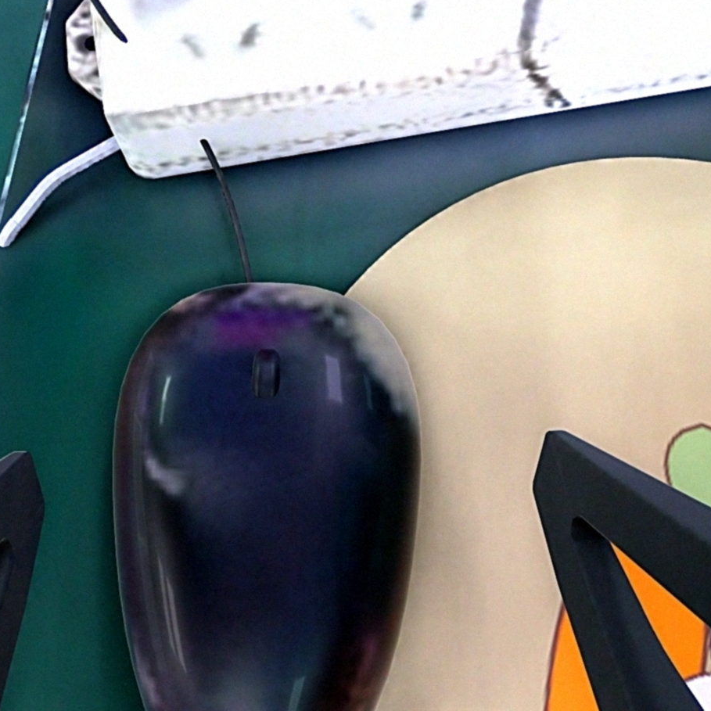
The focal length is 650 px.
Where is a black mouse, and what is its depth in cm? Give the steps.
Pixel: (279, 517)
Opposite edges: (112, 496), (420, 496)
Apparent span = 420 - 112 = 308 px
True span ≈ 6.5 cm
Depth = focal length × true span / apparent span = 650 × 6.5 / 308 = 13.7 cm
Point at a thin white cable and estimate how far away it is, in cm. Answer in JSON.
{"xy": [77, 163], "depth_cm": 16.7}
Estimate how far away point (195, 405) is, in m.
0.137
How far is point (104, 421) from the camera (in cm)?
16.2
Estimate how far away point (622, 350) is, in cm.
16.5
